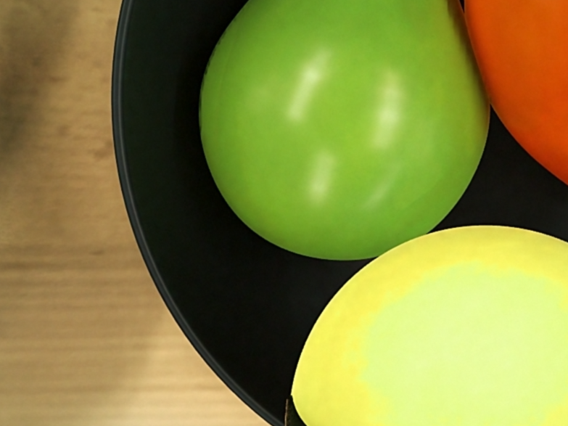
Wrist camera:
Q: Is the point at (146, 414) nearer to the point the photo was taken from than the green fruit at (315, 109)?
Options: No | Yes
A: No
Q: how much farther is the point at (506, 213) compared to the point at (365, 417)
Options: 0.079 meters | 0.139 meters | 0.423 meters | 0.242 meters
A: 0.139 meters
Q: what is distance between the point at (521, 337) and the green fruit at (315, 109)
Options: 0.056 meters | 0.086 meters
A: 0.086 meters
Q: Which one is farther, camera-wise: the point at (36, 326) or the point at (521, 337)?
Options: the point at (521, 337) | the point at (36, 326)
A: the point at (36, 326)
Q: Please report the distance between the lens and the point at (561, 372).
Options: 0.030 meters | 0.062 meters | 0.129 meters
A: 0.129 meters
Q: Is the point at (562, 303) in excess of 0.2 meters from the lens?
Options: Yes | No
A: No
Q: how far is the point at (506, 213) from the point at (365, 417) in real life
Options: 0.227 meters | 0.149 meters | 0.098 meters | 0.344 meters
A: 0.149 meters
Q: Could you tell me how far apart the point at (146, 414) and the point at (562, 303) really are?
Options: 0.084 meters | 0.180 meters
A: 0.180 meters
